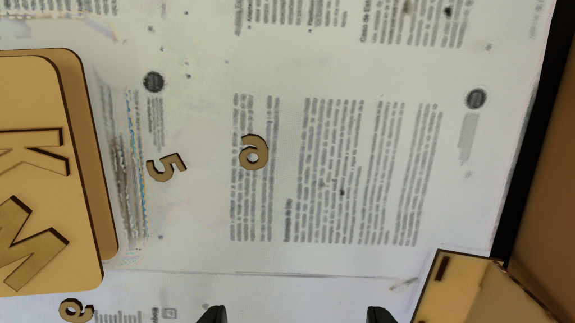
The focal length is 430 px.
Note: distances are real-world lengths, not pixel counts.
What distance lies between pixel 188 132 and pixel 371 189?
0.088 m

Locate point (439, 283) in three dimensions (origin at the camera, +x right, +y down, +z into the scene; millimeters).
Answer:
(77, 62, 220)

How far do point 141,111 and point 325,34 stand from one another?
85 mm

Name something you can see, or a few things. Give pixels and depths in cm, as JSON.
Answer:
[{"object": "small wooden digit", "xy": [68, 314], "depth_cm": 21.8}, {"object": "wooden number", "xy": [170, 157], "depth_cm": 19.0}]

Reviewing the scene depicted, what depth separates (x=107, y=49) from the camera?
6.89 inches

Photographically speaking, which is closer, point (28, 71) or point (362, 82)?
point (28, 71)

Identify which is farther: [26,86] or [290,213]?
[290,213]

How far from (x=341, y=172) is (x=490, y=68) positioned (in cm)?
7.8

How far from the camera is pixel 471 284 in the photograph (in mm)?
221

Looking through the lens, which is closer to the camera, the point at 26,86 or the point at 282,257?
the point at 26,86

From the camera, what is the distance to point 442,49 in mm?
180

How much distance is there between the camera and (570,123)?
181mm

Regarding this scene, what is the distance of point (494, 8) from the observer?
0.175 m

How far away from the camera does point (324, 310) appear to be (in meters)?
0.227

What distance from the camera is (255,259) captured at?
0.214 meters

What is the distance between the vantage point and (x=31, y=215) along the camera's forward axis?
171mm

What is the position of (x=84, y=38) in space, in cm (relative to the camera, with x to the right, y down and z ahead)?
(-8.2, -4.9, 17.3)

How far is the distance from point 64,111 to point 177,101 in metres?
0.044
